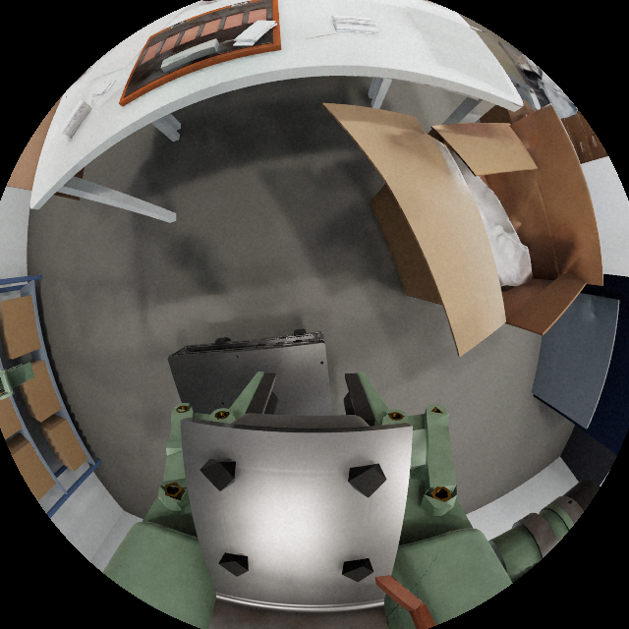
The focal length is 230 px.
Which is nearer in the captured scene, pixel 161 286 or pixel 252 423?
pixel 252 423

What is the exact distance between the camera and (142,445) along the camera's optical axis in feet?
3.86

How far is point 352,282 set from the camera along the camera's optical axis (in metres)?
0.99

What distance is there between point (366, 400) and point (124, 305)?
1.42 meters

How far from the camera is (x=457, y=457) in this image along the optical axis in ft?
3.92

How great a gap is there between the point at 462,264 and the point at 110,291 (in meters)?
1.60

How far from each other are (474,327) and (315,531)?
0.47m

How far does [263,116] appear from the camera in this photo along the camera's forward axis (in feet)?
2.74

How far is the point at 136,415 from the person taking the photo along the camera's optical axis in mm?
1125

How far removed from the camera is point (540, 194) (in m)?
0.33

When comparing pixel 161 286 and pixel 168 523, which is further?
pixel 161 286

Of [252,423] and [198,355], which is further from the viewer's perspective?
[198,355]

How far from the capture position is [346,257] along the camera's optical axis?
96.8cm

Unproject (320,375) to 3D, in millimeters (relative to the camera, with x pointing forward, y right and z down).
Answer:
(666, 19, 182)

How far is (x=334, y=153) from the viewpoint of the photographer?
0.88 m

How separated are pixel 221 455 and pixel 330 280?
38.64 inches

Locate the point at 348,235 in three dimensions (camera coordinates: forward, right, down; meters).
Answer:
(0.952, 0.147, -0.343)

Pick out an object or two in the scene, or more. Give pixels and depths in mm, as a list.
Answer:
- open carton [426, 183]: 330 mm
